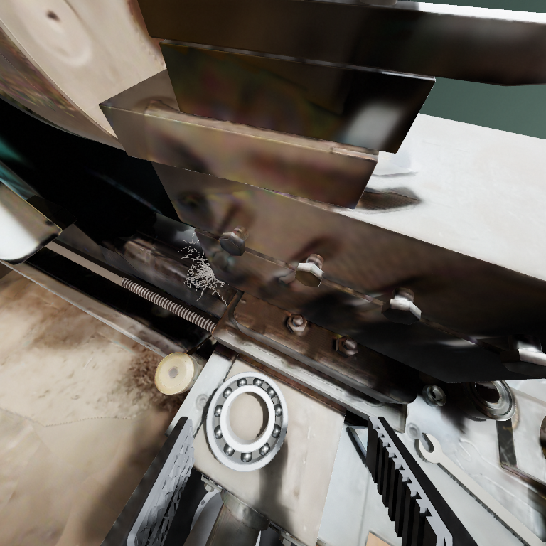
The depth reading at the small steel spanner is 18 centimeters.
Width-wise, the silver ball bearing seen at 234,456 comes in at 7 centimeters.
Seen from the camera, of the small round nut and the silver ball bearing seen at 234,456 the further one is the small round nut.
